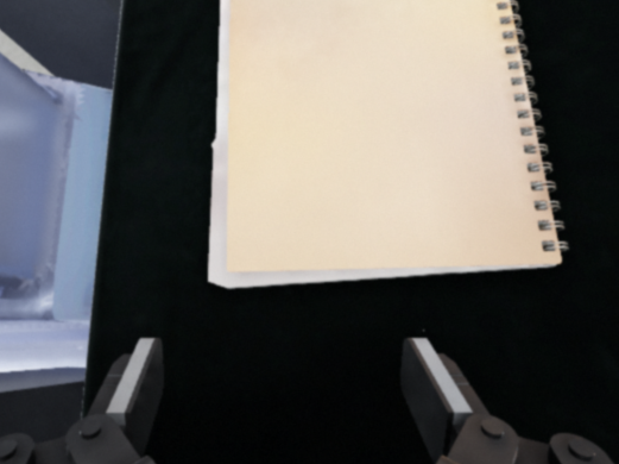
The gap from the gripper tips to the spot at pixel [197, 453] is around 7 centimeters.
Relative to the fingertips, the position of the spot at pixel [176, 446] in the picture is lower.
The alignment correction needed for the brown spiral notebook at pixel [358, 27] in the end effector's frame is 4 centimeters to the right and 12 centimeters up.
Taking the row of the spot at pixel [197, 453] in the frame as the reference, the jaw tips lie above it.
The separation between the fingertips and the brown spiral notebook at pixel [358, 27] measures 16 centimeters.
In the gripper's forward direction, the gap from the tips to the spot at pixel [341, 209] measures 5 centimeters.
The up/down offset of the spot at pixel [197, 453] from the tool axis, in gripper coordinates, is 6 centimeters down.
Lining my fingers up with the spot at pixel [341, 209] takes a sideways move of 3 centimeters to the right.
